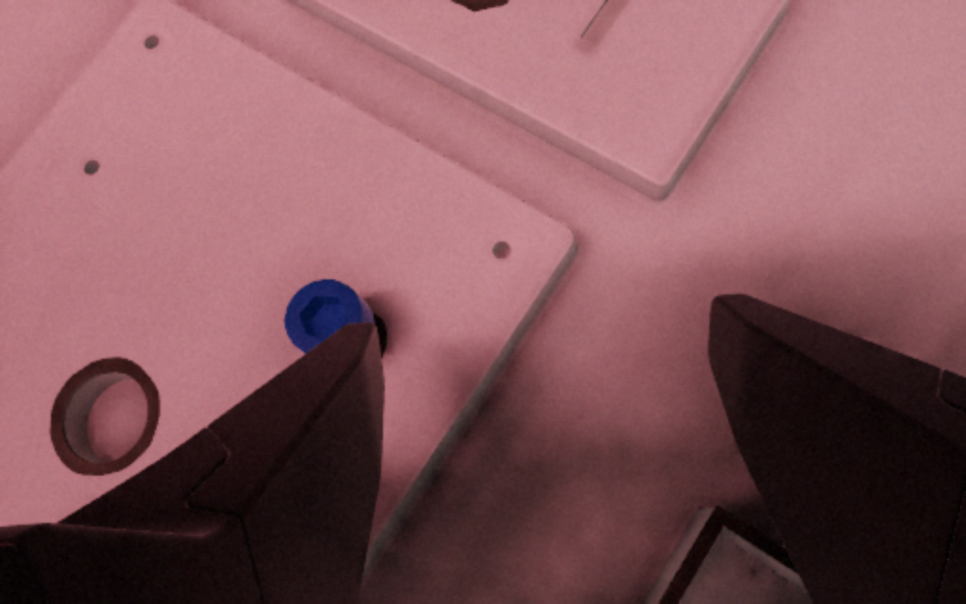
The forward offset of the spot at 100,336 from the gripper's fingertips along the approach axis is 4 cm.
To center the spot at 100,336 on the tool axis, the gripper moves 8 cm to the left and 2 cm down.
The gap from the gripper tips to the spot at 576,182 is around 6 cm.
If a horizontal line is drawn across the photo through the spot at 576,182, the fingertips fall below it.
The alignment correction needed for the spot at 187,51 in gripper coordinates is 7 cm to the left and 3 cm up.
